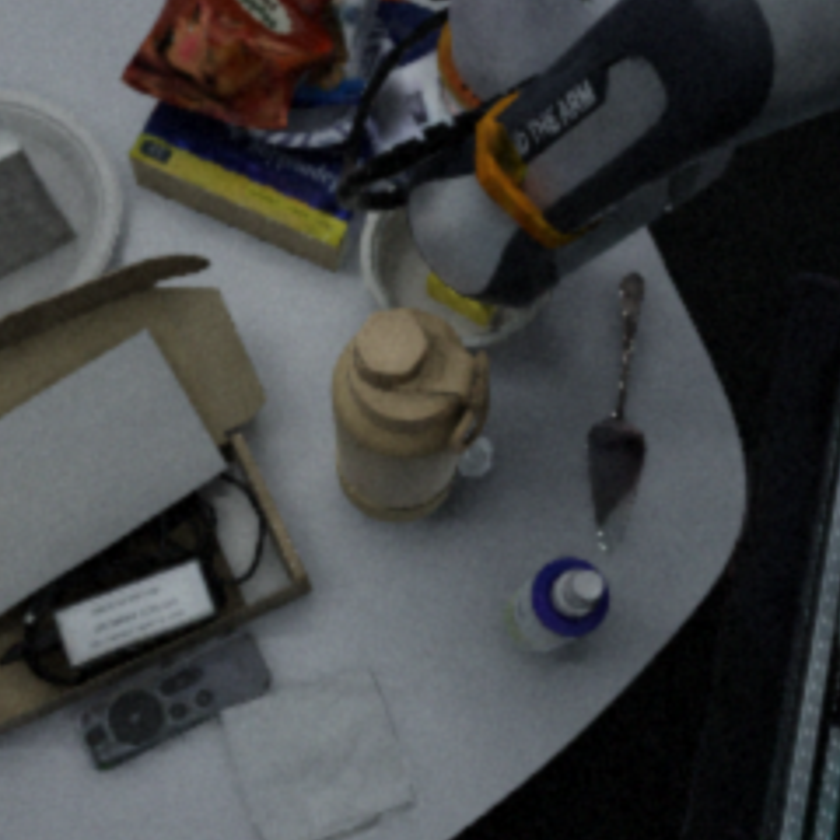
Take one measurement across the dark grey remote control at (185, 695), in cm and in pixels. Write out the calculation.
Actual size ≈ 13.9 cm
Edge pixels: (84, 746), (262, 657)
Size in pixels = √((262 − 84)² + (746 − 657)²) = 199 px
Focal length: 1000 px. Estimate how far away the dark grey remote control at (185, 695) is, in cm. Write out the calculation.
Depth = focal length × actual size ÷ size in pixels = 1000 × 13.9 ÷ 199 = 69.8 cm
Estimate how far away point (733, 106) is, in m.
0.329
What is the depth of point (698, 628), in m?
1.559
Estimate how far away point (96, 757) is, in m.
0.720
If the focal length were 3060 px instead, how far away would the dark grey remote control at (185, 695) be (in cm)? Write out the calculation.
Depth = focal length × actual size ÷ size in pixels = 3060 × 13.9 ÷ 199 = 213.7 cm
